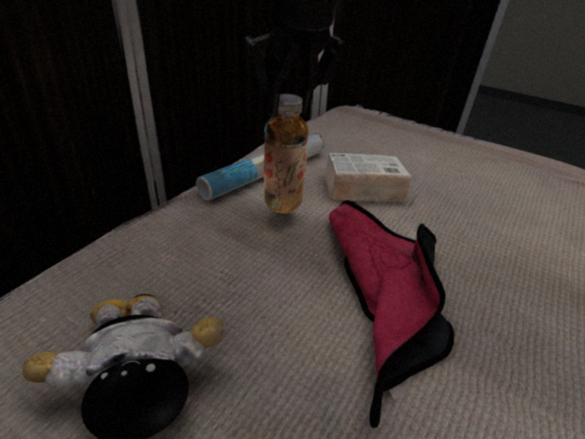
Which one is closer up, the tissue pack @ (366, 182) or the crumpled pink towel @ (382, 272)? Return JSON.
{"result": "crumpled pink towel"}
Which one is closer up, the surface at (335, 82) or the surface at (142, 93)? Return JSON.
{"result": "surface at (142, 93)"}
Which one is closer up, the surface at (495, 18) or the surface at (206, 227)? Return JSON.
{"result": "surface at (206, 227)"}
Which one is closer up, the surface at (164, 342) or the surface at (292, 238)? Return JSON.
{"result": "surface at (164, 342)"}
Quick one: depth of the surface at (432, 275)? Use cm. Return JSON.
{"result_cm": 49.4}
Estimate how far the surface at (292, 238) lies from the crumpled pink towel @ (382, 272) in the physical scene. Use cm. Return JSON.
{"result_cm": 15.9}
